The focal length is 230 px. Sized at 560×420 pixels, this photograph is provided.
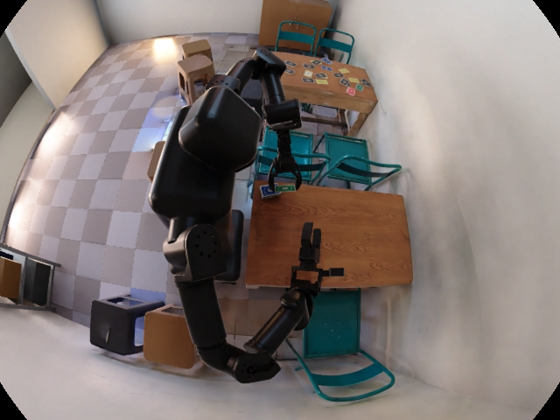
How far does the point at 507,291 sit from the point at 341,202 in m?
0.841

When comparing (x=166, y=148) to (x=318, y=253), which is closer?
(x=166, y=148)

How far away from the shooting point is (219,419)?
0.515m

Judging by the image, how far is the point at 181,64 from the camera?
1692 mm

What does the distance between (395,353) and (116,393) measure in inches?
53.41

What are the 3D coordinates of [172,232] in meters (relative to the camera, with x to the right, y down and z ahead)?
(-0.227, 0.047, 0.442)

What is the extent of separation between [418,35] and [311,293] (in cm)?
150.4

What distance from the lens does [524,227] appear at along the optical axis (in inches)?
16.31

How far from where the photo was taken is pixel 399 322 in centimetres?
102.3

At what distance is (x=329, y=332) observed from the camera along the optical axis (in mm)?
1089

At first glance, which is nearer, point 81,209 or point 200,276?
point 200,276

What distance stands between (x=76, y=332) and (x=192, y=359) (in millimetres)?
984

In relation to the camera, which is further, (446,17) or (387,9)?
(387,9)

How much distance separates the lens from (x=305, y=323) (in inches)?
25.40

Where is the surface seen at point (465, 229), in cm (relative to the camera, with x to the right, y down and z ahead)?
(74.4, 7.9, 69.6)

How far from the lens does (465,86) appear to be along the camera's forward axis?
64.0 centimetres

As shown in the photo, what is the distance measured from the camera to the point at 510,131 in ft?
1.503
